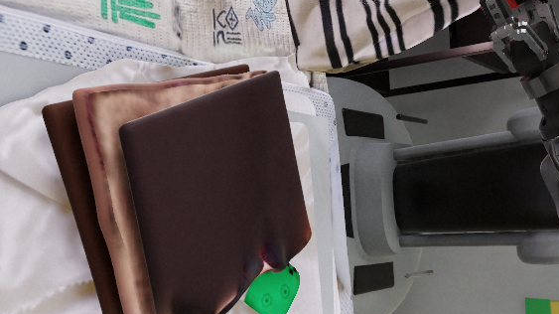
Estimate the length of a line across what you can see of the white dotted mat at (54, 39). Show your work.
Real span ≈ 4.1 cm
Endpoints: (49, 60), (59, 24)
Span in the image = √((59 - 49)² + (60 - 24)²) = 37 px
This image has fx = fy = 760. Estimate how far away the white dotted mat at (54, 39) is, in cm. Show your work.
Distance from the camera = focal length × real span / span in the image = 760 × 4.1 / 37 = 84.2 cm
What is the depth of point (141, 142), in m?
0.748
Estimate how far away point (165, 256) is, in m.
0.753
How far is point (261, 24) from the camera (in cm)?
112.2
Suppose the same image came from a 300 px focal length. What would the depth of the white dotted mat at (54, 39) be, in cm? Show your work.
Distance from the camera = focal length × real span / span in the image = 300 × 4.1 / 37 = 33.2 cm
